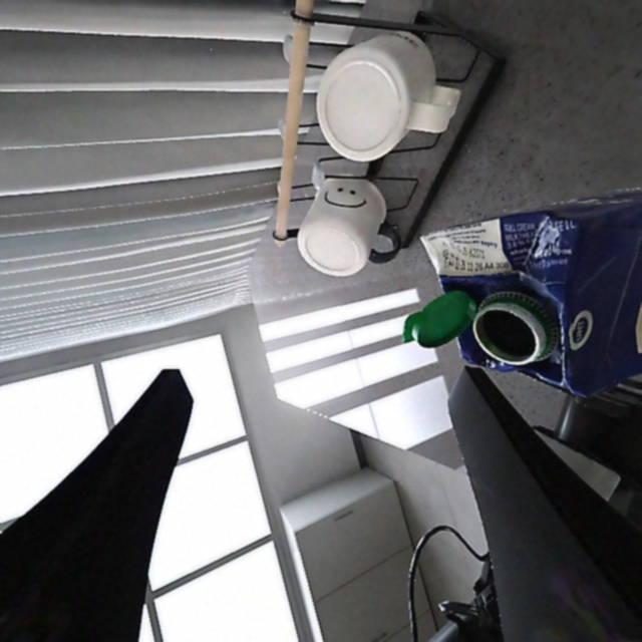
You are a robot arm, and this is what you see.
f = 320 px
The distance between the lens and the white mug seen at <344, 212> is 14 inches.
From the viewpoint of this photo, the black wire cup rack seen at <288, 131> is 12 inches away.
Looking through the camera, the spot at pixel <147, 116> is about 20 inches away.
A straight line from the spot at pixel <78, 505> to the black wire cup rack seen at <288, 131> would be 13 inches long.
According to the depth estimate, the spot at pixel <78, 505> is 3 inches from the camera.
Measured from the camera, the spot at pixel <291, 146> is 13 inches away.
